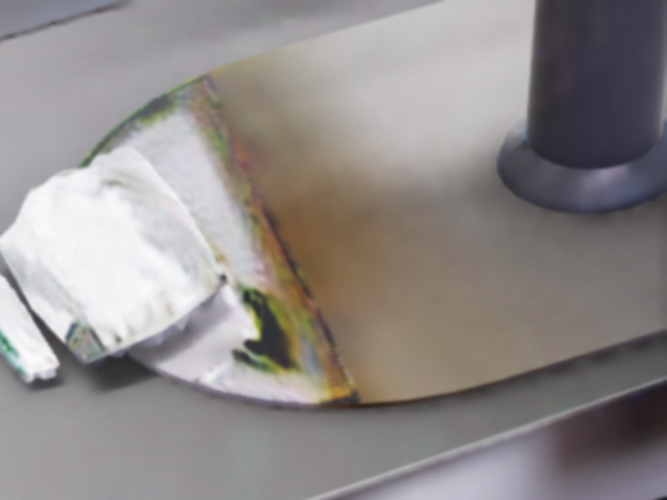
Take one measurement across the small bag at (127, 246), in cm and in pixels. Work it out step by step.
True size ≈ 3.2 cm
Edges: (30, 305), (187, 211)
Size in pixels = sqrt((187 - 30)^2 + (305 - 211)^2) = 183 px
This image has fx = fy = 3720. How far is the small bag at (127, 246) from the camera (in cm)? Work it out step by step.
Depth = focal length * true size / size in pixels = 3720 * 3.2 / 183 = 65.0 cm
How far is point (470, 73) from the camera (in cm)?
68.4
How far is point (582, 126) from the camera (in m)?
0.64
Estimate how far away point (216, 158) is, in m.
0.67
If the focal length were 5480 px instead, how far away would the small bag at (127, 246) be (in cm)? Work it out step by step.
Depth = focal length * true size / size in pixels = 5480 * 3.2 / 183 = 95.8 cm
